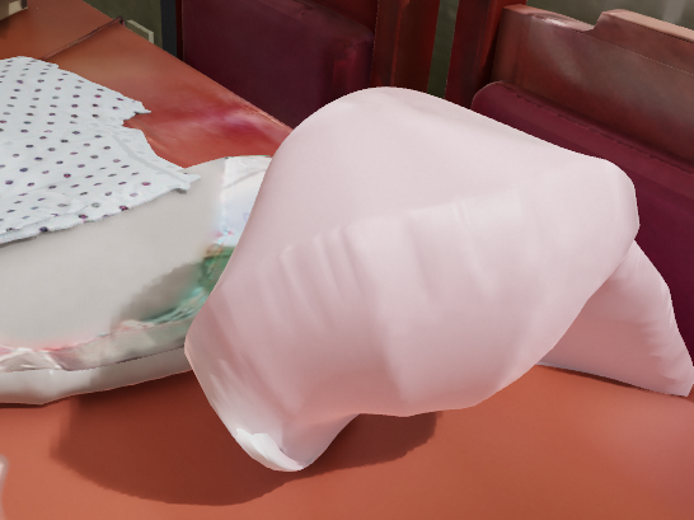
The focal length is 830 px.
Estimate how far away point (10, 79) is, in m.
0.866
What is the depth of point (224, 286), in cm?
34.7
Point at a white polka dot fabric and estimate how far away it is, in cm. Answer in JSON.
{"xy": [40, 163], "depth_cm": 71.9}
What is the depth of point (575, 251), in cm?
36.8
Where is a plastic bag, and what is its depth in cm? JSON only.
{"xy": [319, 298], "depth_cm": 34.0}
